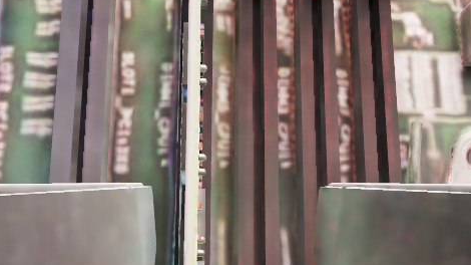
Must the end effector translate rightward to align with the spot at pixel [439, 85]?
Yes
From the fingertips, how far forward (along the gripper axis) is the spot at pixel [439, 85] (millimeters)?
Something like 33 millimeters.
